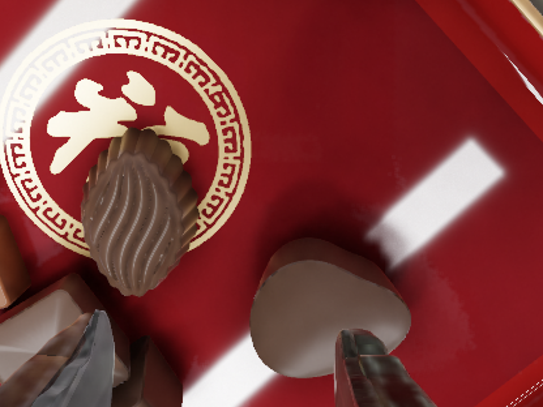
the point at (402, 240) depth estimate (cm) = 22.0
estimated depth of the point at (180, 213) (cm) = 20.8
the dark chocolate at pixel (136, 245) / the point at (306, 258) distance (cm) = 3.7
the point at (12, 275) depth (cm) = 21.8
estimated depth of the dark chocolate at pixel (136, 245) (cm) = 20.7
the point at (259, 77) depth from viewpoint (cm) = 20.8
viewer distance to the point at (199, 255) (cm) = 22.3
